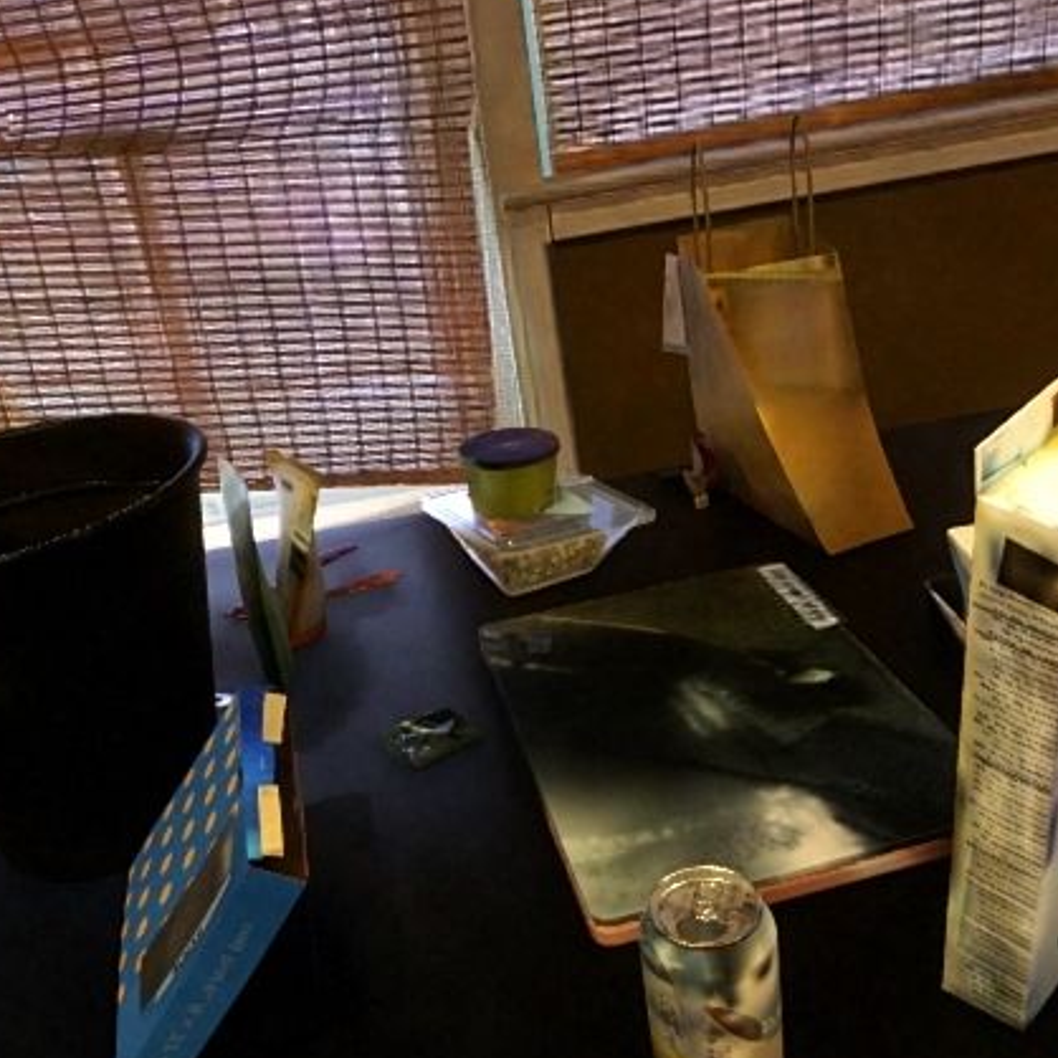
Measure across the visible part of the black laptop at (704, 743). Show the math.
Actual size ≈ 28.2 cm
Opposite edges: (534, 789), (908, 689)
Size in pixels = √((908 − 534)² + (789 − 689)²) = 387 px
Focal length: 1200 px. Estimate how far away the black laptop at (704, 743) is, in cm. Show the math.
Depth = focal length × actual size ÷ size in pixels = 1200 × 28.2 ÷ 387 = 87.4 cm
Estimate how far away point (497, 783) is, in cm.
88.3
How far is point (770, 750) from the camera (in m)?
0.828
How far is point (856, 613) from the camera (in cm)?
102.0
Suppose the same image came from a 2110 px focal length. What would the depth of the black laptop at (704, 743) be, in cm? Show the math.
Depth = focal length × actual size ÷ size in pixels = 2110 × 28.2 ÷ 387 = 153.8 cm
